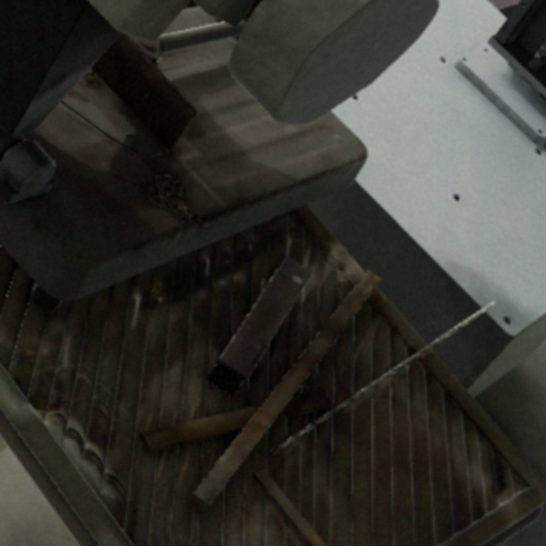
Operator: What distance separates the long reddish brown bar located at (x=250, y=352) from the camera?
Robot: 1.28 meters
Operator: Tell me the distance from the viewpoint to the surface at (x=425, y=294).
Robot: 1.82 meters
Operator: Camera-to-yellowish-brown strip located at (x=222, y=424) range?
Robot: 1.24 meters
Operator: Which of these two is further from the camera: the surface at (x=398, y=416), the surface at (x=490, y=285)?
Robot: The surface at (x=490, y=285)
Operator: Straight-line distance, the surface at (x=95, y=373) to the yellowish-brown strip located at (x=222, y=424)?
Robot: 0.11 meters
Operator: Is the surface at (x=95, y=373) more in the foreground than the surface at (x=323, y=147)?
Robot: Yes
Operator: What's the camera's distance to the surface at (x=410, y=413)?
Robot: 1.37 meters
